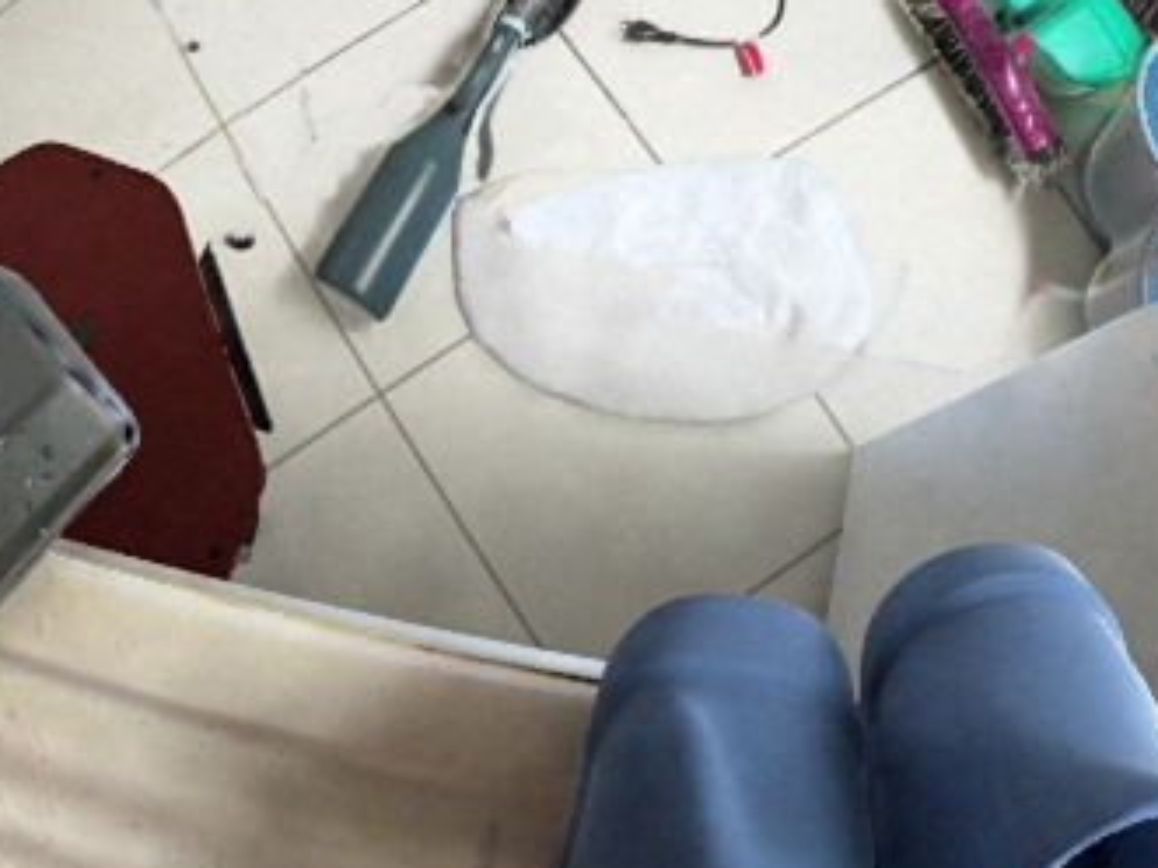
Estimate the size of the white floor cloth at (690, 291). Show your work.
Physical size ≈ 47.5 cm
Opposite edges: (458, 310), (867, 277)
Size in the image = sqrt((867 - 458)^2 + (310 - 277)^2) = 410 px
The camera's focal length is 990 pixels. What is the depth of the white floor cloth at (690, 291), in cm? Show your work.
Distance from the camera = focal length * physical size / size in the image = 990 * 47.5 / 410 = 114.7 cm
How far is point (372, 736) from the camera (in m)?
0.23
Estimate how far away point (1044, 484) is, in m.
0.55
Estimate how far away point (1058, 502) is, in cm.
52.4
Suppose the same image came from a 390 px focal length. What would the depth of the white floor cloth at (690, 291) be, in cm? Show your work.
Distance from the camera = focal length * physical size / size in the image = 390 * 47.5 / 410 = 45.2 cm
